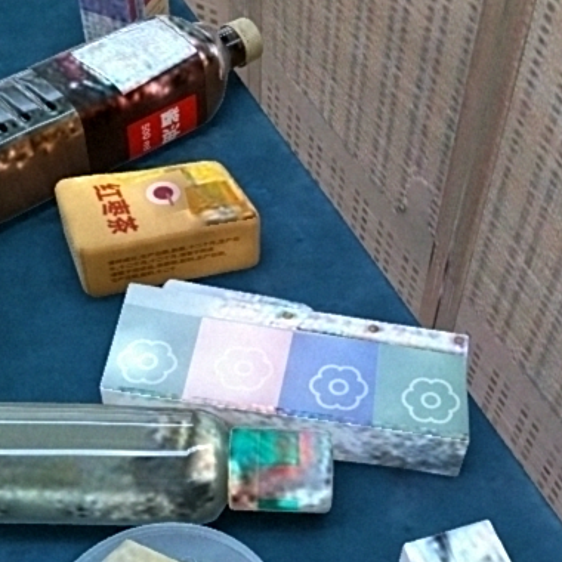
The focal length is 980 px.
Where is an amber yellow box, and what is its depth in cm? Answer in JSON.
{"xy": [172, 219], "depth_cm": 58.0}
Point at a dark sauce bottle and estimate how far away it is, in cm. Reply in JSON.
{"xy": [98, 127], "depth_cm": 61.9}
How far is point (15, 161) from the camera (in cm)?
59.1
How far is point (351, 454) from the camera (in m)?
0.538
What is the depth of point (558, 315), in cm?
91.2
